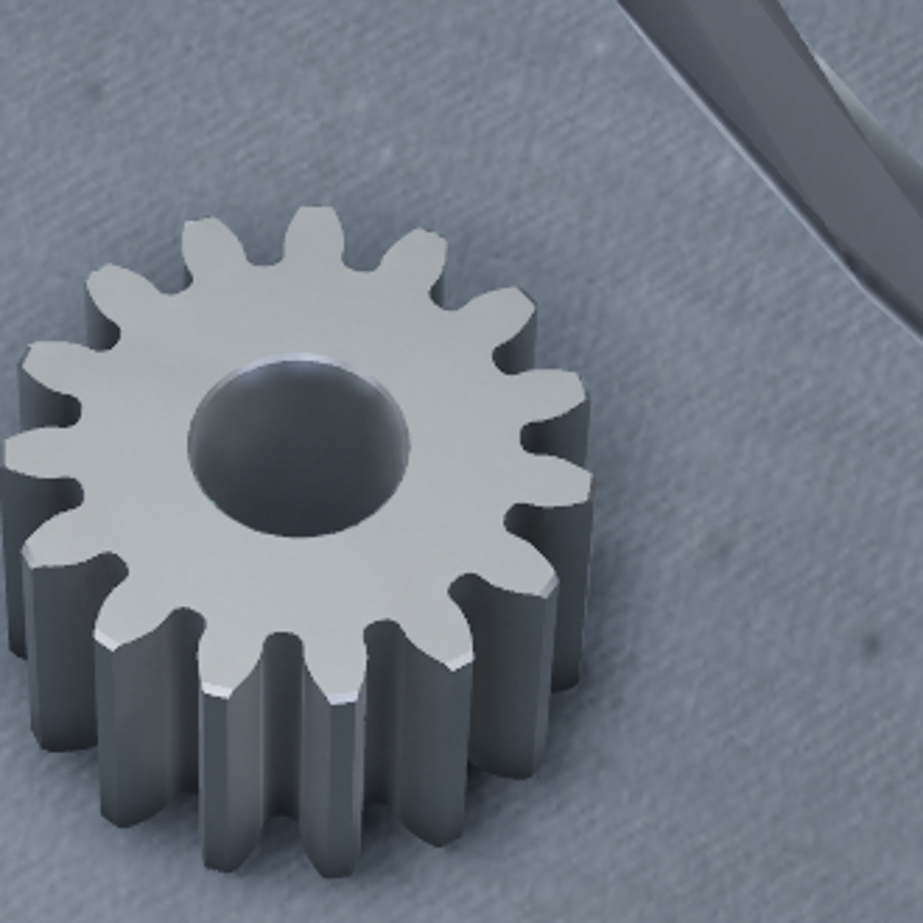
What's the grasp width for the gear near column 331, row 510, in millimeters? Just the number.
43

